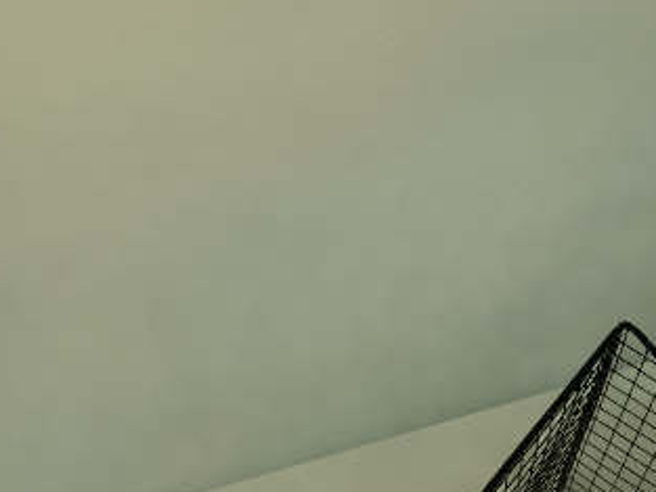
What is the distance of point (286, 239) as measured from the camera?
477 mm

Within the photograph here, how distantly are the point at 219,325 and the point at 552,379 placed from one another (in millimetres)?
303

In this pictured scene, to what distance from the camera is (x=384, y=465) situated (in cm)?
66.4

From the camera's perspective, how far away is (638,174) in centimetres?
52.7

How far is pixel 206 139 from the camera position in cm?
40.9

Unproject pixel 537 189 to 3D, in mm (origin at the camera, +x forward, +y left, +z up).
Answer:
(509, -122, 33)

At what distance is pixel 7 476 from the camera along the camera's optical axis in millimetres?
564

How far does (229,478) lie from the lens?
652 millimetres

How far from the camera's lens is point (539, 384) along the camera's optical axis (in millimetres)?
690

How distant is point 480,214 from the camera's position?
510 millimetres

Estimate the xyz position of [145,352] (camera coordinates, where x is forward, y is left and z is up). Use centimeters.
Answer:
(51.3, 10.4, -6.1)

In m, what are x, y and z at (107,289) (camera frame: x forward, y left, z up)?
(0.465, 0.114, -0.023)

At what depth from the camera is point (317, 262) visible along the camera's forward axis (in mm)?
499
